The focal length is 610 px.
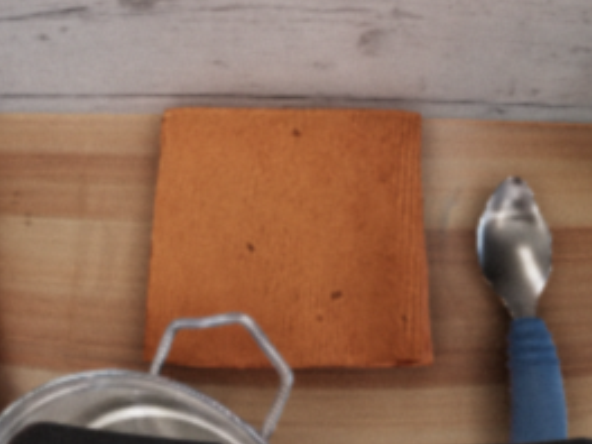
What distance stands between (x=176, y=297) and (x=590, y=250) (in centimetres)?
15.9

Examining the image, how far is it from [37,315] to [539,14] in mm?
208

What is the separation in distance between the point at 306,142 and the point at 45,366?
0.129 m

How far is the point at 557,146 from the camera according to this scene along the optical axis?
237mm

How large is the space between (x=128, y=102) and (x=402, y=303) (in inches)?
5.21

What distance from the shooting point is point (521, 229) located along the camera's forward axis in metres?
0.223

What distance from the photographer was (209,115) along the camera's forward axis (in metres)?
0.228

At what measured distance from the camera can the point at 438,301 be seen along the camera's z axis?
0.710 feet

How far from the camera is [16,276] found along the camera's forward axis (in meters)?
0.220

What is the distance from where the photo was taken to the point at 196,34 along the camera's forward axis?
19.3cm

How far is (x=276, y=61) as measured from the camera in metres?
0.207

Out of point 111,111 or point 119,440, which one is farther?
point 111,111

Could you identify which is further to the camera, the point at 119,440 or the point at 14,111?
the point at 14,111

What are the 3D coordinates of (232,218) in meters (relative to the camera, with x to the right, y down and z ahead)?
(-0.023, -0.001, 0.218)

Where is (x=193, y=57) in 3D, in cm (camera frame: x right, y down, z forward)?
(-3.6, -5.8, 20.6)

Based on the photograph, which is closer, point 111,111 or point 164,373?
point 164,373

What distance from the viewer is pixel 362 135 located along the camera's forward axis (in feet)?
0.746
